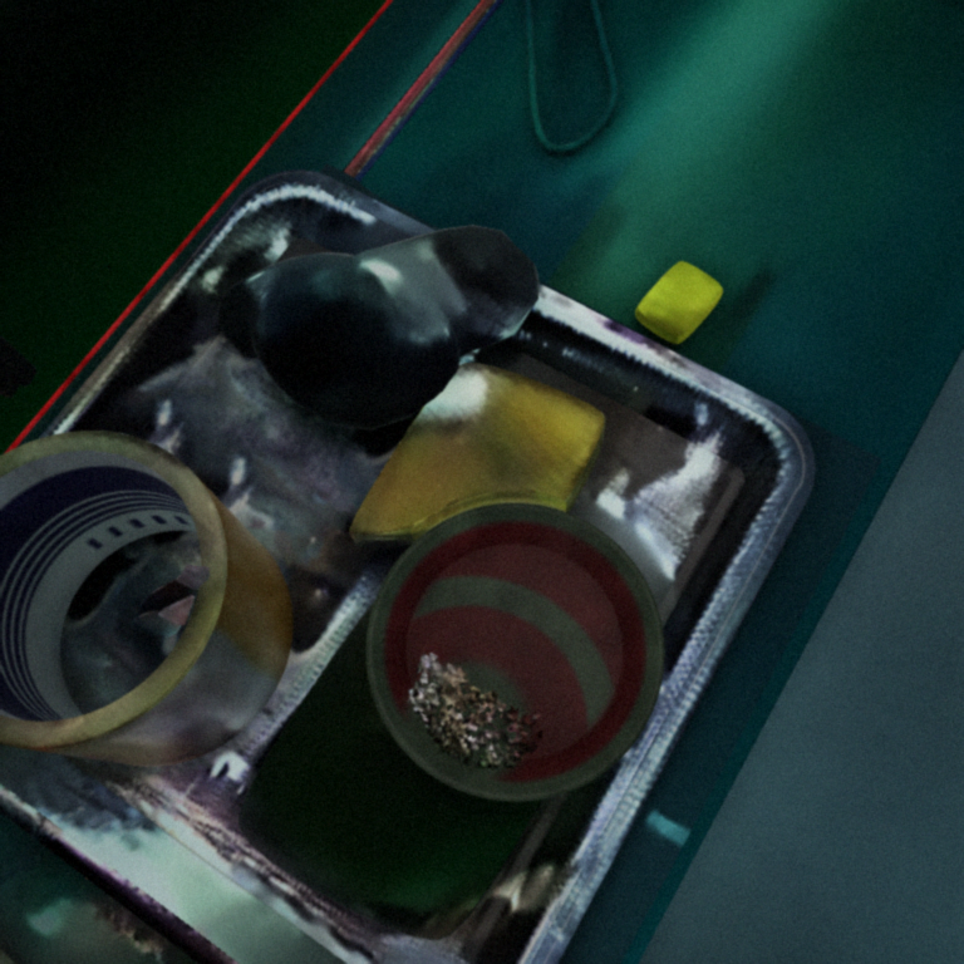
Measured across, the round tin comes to 3.8 in.
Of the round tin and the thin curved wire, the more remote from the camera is the thin curved wire.
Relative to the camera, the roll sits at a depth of 11.3 in.
